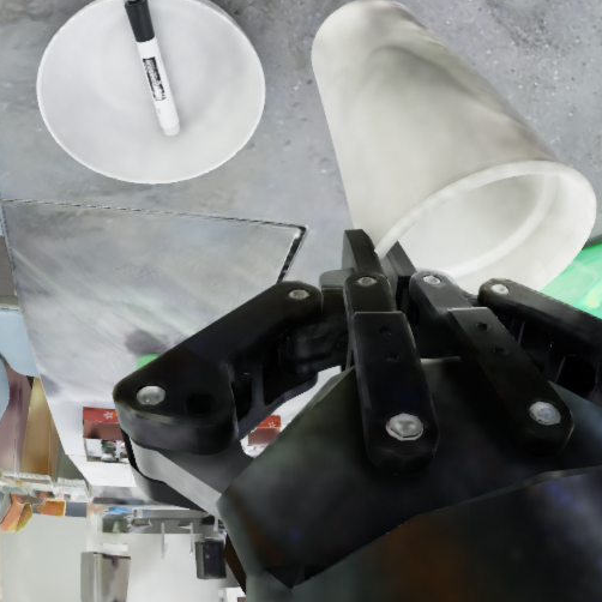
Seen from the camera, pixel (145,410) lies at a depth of 8.3cm.
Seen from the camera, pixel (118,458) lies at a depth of 109.7cm.
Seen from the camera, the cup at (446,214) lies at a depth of 21.7cm.
